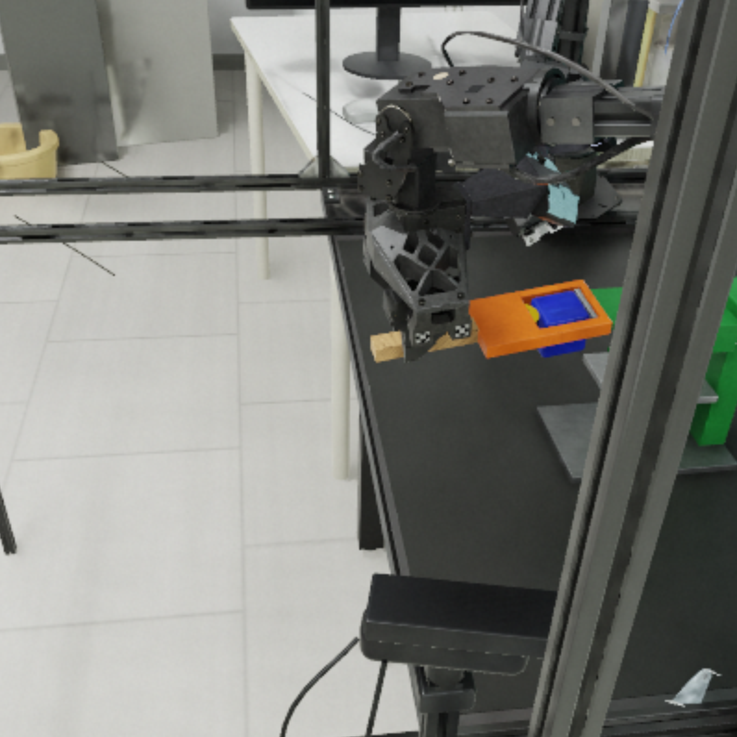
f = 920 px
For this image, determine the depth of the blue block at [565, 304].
0.79 meters

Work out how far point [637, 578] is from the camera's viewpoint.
0.28 meters

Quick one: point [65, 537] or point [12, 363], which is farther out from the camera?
Point [12, 363]

